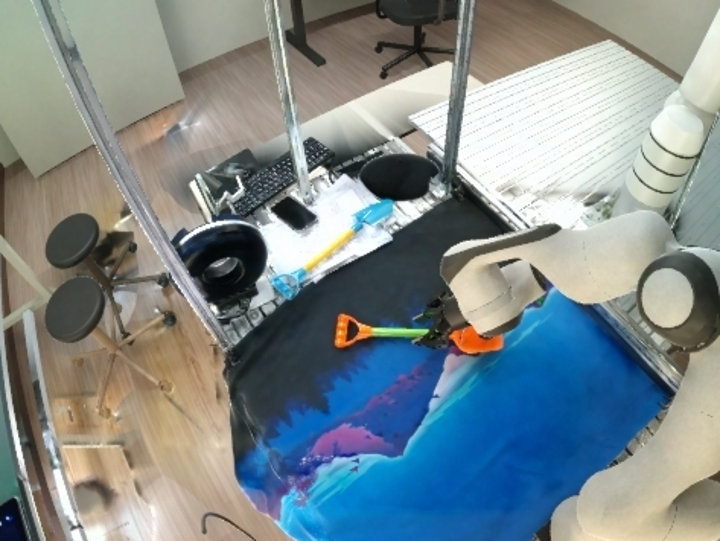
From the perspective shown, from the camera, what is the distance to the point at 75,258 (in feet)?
5.485

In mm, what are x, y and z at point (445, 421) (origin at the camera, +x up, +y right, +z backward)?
(-332, 182, -984)

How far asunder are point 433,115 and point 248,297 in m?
0.819

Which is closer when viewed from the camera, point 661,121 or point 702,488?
point 702,488

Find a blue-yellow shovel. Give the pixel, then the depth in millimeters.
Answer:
(379, 211), 1280 millimeters

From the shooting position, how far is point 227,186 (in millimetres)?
1447

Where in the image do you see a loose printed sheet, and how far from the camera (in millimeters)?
[328,197], 1363 millimeters

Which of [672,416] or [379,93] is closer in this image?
[672,416]

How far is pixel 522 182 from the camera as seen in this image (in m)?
1.269

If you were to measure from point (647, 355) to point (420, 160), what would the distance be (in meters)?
0.815

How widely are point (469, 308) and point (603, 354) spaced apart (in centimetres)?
47.8

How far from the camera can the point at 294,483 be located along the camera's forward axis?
0.930 metres

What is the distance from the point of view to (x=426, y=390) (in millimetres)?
1027

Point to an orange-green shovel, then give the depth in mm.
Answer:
(384, 331), 1092 mm

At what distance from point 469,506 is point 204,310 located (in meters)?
0.688

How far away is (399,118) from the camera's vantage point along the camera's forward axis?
158.8cm

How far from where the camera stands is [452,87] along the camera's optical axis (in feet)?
3.452

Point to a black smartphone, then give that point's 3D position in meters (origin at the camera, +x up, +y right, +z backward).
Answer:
[300,217], at (0.149, -0.168, -1.311)

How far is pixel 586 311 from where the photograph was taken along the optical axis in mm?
1095

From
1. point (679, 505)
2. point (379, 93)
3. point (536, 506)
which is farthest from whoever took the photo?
point (379, 93)

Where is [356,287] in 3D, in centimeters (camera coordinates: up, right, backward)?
(-4.2, -0.8, -119.4)
